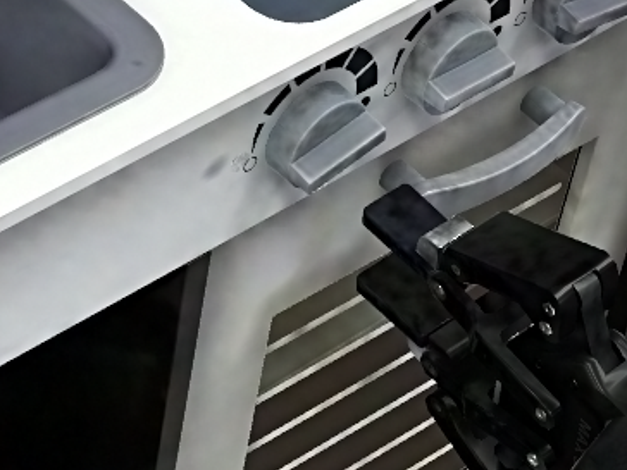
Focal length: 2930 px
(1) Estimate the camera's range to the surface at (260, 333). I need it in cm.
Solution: 117.1 centimeters
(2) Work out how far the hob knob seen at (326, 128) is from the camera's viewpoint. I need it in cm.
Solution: 105.7 centimeters
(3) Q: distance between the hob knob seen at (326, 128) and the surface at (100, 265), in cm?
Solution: 9.7 centimeters
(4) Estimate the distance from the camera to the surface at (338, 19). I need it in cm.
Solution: 102.9 centimeters
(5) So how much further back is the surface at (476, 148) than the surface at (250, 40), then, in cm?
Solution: 18.6 centimeters
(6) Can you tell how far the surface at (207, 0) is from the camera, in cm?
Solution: 102.6 centimeters
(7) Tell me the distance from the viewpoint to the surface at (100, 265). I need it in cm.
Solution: 103.2 centimeters
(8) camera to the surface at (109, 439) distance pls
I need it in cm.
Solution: 117.2 centimeters
